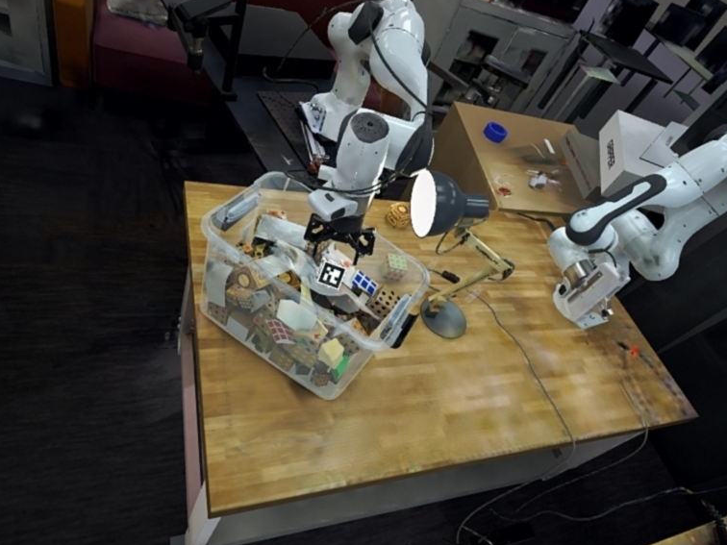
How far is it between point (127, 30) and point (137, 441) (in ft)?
6.271

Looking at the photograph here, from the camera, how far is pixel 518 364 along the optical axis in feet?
4.660

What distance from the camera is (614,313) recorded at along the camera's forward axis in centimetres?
176.3

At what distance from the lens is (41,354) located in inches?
65.66

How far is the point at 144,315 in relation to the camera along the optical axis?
1.895 metres

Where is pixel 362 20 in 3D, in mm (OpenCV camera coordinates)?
(-3, -584, 1122)

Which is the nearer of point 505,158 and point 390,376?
point 390,376

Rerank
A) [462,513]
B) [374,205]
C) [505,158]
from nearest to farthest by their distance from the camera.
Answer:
[374,205] → [462,513] → [505,158]

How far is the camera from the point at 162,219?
7.314ft

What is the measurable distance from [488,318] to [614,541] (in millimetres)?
1277

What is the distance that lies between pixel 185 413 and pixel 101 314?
58.9 cm

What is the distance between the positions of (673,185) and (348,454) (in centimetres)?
102.9

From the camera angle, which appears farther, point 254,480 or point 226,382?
point 226,382

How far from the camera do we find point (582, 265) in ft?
4.370

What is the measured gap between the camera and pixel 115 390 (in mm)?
1679

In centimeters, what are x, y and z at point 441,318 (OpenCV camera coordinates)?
(22.9, 13.5, 141.4)

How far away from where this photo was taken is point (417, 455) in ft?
3.664

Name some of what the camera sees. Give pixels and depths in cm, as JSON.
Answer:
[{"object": "puzzle box", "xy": [394, 216], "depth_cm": 159.3}]
